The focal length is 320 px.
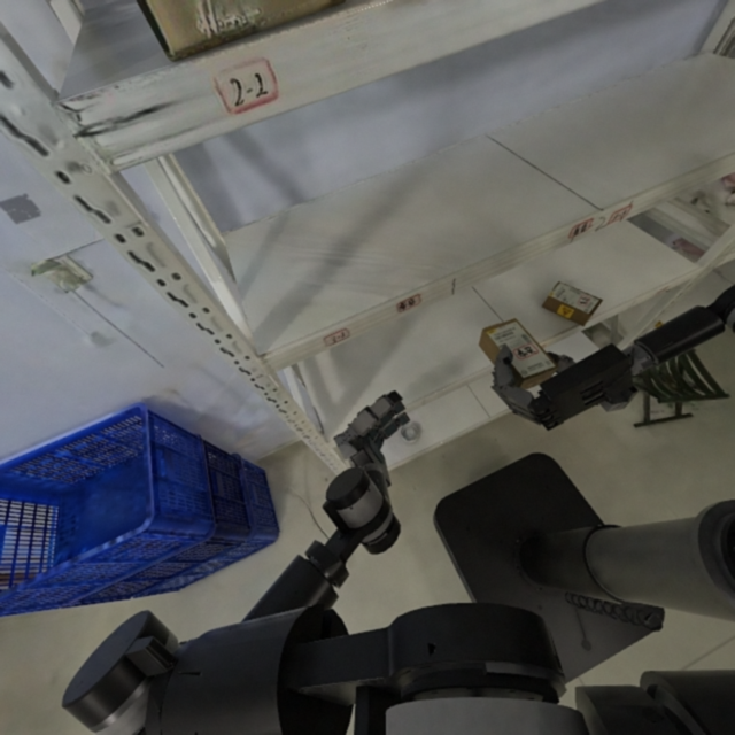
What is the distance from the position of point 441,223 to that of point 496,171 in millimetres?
215

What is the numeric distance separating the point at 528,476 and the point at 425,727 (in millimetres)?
1370

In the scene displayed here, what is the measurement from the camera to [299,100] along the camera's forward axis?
11.36 inches

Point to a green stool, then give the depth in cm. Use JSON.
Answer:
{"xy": [718, 394], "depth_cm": 148.4}

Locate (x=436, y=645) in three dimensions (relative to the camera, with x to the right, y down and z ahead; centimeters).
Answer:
(3.4, 13.8, 15.6)

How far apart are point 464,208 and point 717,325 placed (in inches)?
18.05

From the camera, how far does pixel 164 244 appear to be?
0.34 m

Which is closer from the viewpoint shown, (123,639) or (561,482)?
(123,639)

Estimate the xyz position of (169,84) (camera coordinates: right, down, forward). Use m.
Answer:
(-0.155, -0.222, 0.248)

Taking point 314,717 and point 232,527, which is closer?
point 314,717

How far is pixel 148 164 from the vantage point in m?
0.49

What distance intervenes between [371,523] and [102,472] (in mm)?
1397

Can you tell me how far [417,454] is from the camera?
1.49 metres

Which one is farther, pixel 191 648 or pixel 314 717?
pixel 191 648

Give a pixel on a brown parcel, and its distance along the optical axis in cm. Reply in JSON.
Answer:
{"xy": [570, 298], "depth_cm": 103.3}

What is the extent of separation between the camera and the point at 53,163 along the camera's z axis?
258 mm

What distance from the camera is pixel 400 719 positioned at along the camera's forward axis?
0.483 feet

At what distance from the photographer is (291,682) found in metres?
0.20

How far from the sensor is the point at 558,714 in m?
0.14
